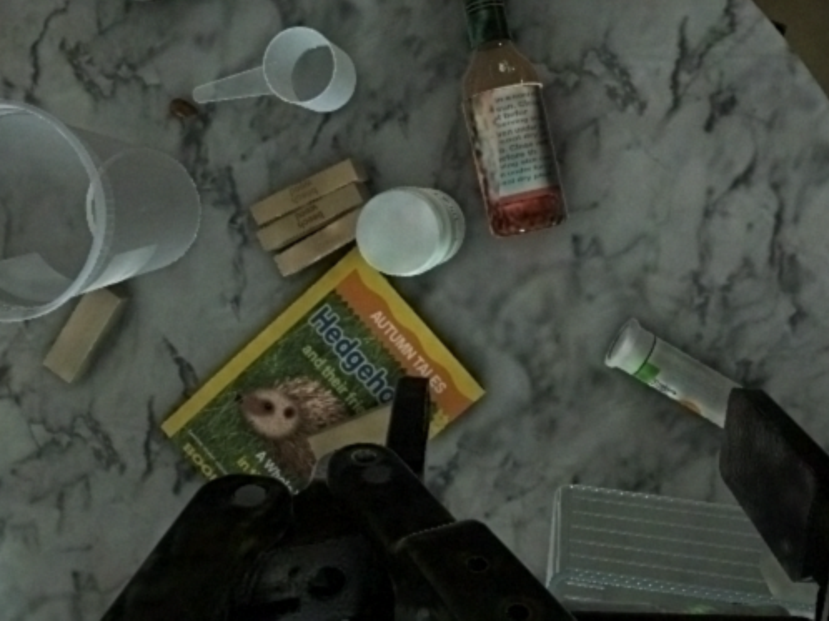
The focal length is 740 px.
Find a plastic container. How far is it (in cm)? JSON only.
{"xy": [85, 202], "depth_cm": 52.1}
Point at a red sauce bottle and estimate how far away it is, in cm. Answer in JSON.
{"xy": [516, 85], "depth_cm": 43.3}
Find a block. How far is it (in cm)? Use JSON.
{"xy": [317, 242], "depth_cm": 47.9}
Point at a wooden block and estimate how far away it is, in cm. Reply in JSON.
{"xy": [77, 335], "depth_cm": 51.7}
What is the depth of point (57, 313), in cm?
53.5
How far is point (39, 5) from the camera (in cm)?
51.8
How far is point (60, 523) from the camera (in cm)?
54.8
